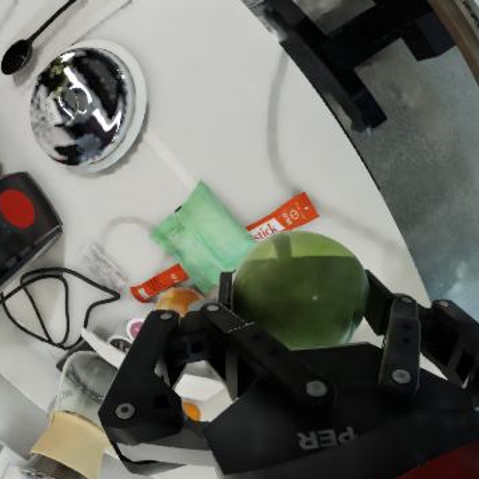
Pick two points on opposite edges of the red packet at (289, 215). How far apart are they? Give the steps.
Physical size ≈ 7.3 cm
Endpoints: (253, 236), (312, 203)
Apparent size = √((312 - 253)² + (236 - 203)²) = 68 px
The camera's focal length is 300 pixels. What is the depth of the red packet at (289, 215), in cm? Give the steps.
Depth = focal length × physical size / apparent size = 300 × 7.3 / 68 = 32.2 cm
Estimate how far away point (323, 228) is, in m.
0.33
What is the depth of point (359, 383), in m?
0.08
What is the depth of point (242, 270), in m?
0.14
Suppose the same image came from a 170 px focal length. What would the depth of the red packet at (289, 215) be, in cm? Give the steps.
Depth = focal length × physical size / apparent size = 170 × 7.3 / 68 = 18.2 cm
